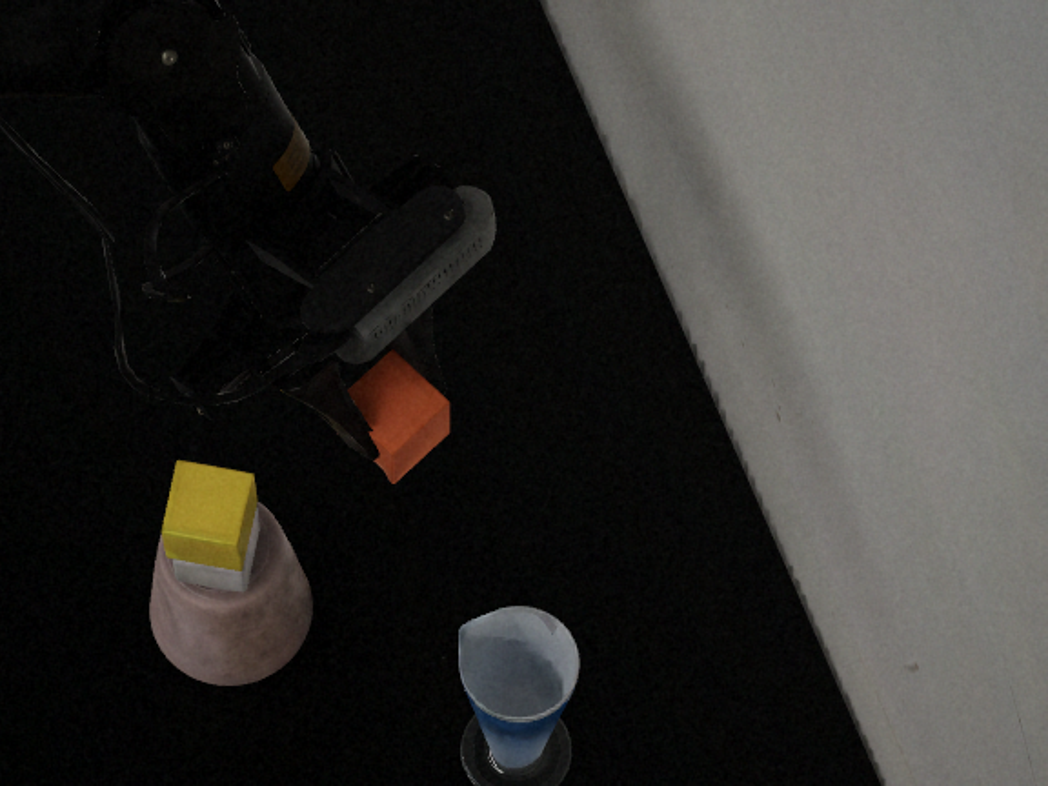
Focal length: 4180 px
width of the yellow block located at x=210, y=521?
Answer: 0.04 m
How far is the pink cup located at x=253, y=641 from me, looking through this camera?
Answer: 1.90 m
